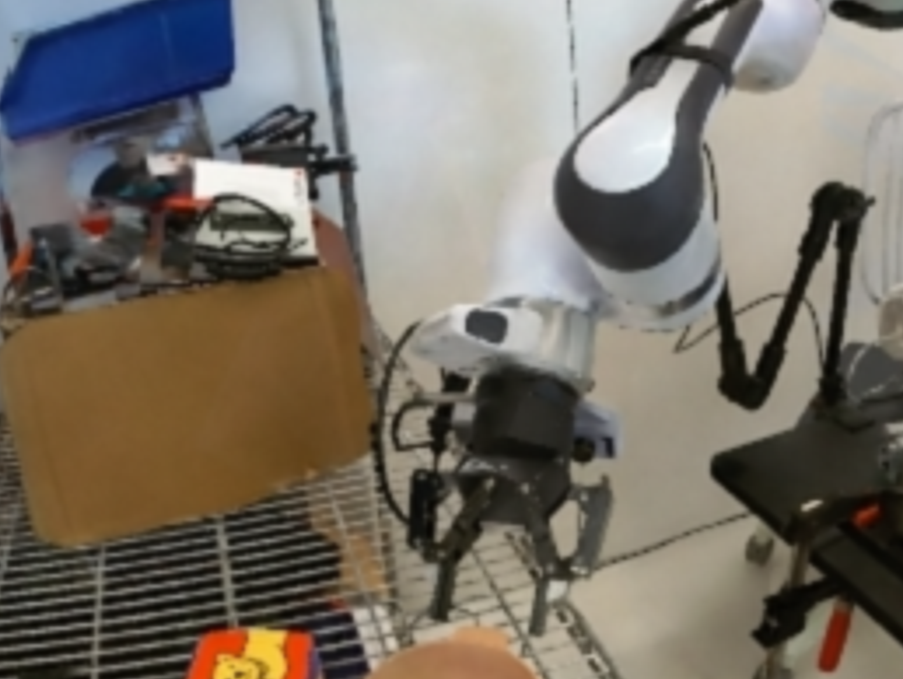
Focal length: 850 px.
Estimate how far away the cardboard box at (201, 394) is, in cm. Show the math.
Actual size ≈ 35.5 cm
Edge pixels: (10, 433), (360, 363)
Size in pixels = √((360 - 10)² + (433 - 363)²) = 357 px
Distance = focal length × actual size / size in pixels = 850 × 35.5 / 357 = 84.5 cm
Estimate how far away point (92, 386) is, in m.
0.793
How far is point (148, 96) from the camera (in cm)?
106.4
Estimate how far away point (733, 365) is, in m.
0.715
